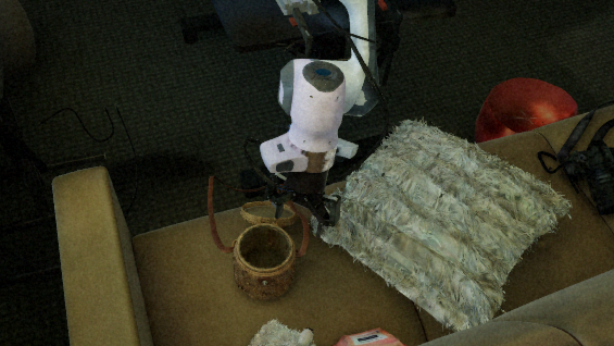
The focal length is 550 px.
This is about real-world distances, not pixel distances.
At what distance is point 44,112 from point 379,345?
5.423 ft

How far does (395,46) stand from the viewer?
1.44 metres

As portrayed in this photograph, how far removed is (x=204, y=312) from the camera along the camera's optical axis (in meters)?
1.17

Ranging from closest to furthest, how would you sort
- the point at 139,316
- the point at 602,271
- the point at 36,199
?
the point at 139,316
the point at 602,271
the point at 36,199

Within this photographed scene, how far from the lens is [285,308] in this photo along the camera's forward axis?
1.18m

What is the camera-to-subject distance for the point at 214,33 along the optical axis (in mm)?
2482

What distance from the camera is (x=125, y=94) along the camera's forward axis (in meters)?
2.21

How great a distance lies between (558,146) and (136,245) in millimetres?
1180

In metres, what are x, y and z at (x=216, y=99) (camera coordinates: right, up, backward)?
(-0.366, 0.298, -2.217)

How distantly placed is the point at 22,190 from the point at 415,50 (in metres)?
1.71

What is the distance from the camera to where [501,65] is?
96.82 inches

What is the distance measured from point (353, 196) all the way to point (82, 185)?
0.60 meters

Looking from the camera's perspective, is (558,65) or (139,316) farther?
(558,65)

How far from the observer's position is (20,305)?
1.63 metres

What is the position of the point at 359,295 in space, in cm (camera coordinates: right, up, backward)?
(11.6, -27.2, -122.2)

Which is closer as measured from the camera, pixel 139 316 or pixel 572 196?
pixel 139 316

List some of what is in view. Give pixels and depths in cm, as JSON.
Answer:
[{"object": "round wicker bag", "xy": [257, 248], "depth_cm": 124.7}, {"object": "cream shaggy pillow", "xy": [445, 242], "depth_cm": 115.1}]

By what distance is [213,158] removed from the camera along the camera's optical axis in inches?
79.72
